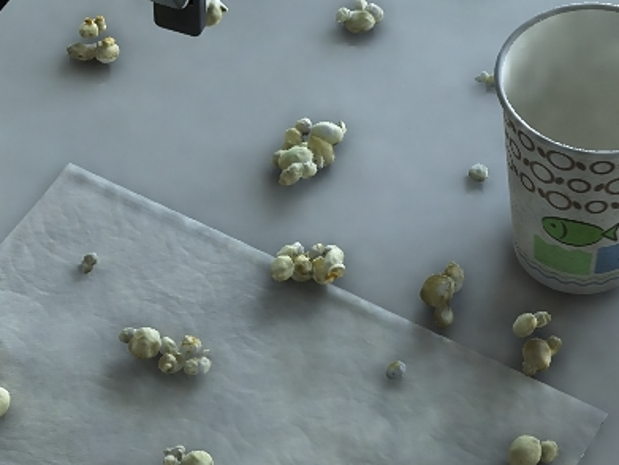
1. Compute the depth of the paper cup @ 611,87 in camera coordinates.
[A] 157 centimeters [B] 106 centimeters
[A] 157 centimeters
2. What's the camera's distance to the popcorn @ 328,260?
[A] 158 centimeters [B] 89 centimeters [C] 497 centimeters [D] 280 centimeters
[A] 158 centimeters
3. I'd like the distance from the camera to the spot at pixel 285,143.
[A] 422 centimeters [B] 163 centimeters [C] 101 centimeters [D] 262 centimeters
[B] 163 centimeters
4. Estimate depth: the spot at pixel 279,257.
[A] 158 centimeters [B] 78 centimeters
[A] 158 centimeters
